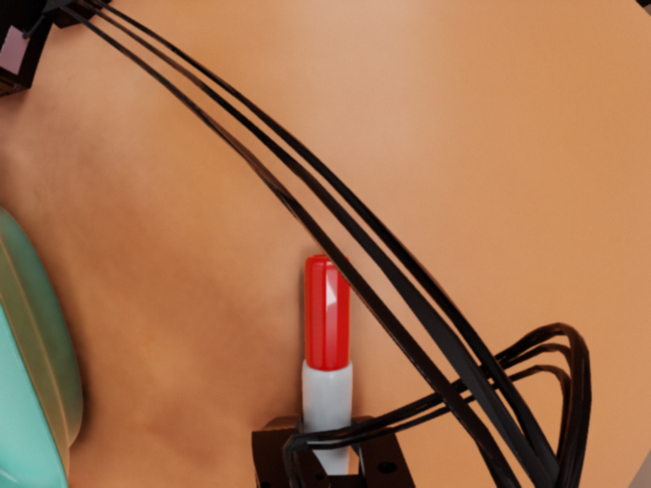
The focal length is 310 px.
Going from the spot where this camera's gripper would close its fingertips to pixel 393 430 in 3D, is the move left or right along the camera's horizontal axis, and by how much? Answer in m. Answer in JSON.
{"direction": "right", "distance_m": 0.018}

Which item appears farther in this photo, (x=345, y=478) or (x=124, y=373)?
(x=124, y=373)

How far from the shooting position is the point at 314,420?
0.094 metres

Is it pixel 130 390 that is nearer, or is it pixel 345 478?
pixel 345 478

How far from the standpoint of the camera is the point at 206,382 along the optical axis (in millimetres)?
106

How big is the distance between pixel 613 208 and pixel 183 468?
0.266 metres

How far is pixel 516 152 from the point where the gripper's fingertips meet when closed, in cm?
14.1

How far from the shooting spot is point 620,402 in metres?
0.141

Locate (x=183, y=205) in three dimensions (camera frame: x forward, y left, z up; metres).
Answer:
(0.100, 0.050, 0.014)

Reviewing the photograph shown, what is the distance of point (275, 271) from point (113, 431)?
0.116m

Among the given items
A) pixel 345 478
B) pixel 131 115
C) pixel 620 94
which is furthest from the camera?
pixel 620 94

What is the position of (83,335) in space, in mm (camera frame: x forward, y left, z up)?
(99, 103, -39)

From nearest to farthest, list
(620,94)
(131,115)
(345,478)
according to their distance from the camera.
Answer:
(345,478), (131,115), (620,94)

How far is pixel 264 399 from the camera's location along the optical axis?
10.9 centimetres

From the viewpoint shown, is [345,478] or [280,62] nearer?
[345,478]

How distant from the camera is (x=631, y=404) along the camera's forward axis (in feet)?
0.476

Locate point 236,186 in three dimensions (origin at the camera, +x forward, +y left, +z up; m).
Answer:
(0.102, 0.031, 0.020)

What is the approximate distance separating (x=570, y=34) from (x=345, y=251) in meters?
0.189

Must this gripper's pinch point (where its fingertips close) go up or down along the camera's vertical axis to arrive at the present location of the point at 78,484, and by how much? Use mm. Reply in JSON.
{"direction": "down", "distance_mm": 76}

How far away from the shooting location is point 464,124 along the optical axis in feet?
0.356

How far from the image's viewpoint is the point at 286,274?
106mm

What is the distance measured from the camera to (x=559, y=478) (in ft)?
0.039

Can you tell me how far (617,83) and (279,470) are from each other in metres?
0.266

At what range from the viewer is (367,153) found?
0.106 metres

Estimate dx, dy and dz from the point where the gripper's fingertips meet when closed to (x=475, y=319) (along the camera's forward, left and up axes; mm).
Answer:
(7, -68, 39)

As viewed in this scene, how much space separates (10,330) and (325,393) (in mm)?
102

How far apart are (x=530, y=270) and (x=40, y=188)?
0.220 meters
